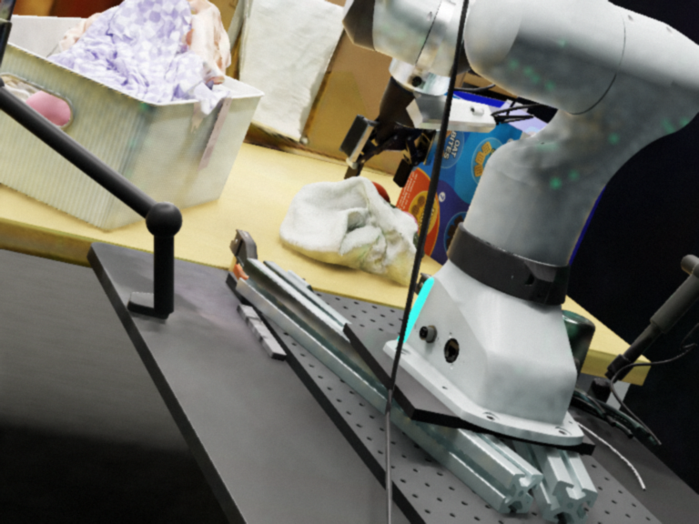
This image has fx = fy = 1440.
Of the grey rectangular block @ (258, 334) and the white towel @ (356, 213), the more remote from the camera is the white towel.
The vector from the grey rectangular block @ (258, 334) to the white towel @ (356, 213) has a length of 1.4 ft.
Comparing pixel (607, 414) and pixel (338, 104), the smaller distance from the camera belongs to pixel (607, 414).
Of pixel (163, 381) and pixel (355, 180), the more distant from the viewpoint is pixel (355, 180).
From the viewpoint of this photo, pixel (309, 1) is 7.8 ft away.
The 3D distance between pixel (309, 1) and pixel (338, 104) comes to 0.7 ft.
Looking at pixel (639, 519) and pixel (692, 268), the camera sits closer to pixel (639, 519).
